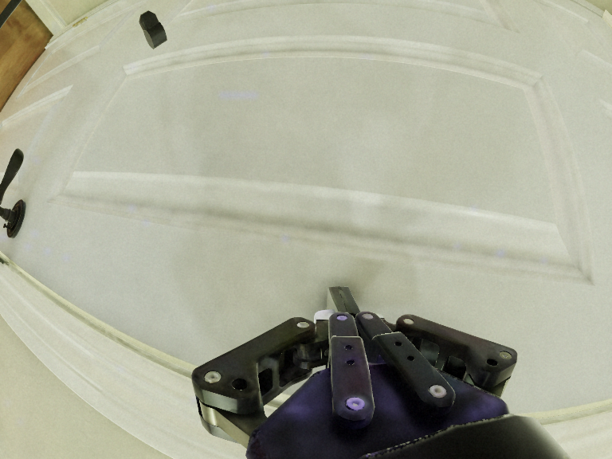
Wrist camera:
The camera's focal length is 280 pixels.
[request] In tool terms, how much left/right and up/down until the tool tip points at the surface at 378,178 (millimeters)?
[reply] right: 38 millimetres; up: 74 millimetres
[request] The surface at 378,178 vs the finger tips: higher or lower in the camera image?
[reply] higher
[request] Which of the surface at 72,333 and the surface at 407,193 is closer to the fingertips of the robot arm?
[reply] the surface at 407,193
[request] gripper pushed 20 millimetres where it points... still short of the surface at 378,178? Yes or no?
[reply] yes
